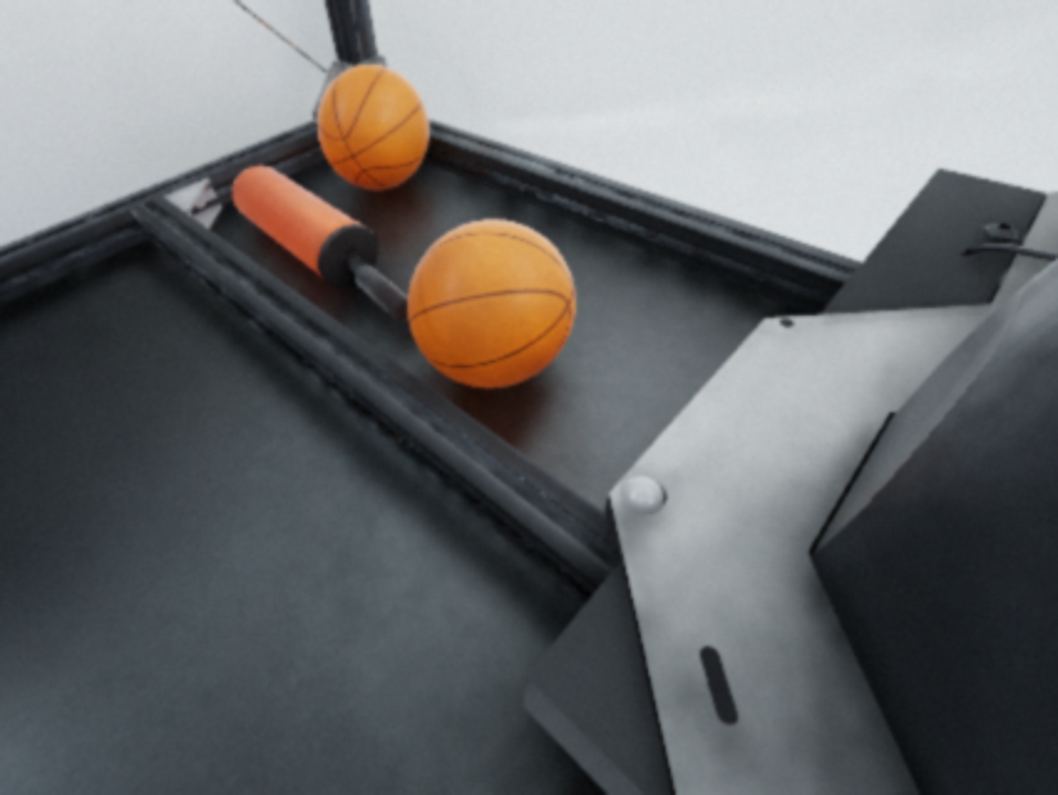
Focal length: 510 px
The physical width of the basketball at (x=378, y=150) comes out to 6.4 centimetres.
The estimated width of the small basketball at (x=492, y=294) is 6.0 centimetres.
Measured from the camera, the small basketball at (x=492, y=294) is 16.7 centimetres away.
The camera is separated from the basketball at (x=378, y=150) by 29.2 centimetres.
From the small basketball at (x=492, y=294) to the basketball at (x=378, y=150) it is 17.4 centimetres.
